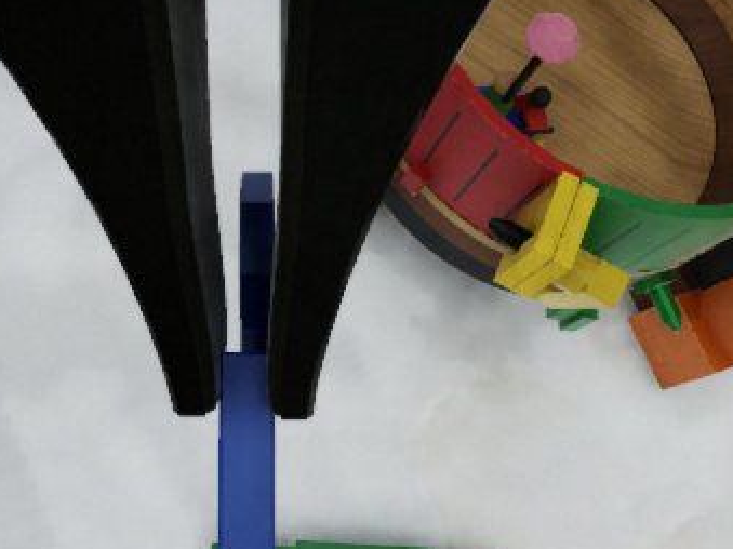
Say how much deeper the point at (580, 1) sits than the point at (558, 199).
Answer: 143 mm
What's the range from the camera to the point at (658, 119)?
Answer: 381 mm
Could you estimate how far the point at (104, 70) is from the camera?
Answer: 78 mm
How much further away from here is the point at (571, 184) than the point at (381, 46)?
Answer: 176 mm
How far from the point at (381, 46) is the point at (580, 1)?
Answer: 349 mm
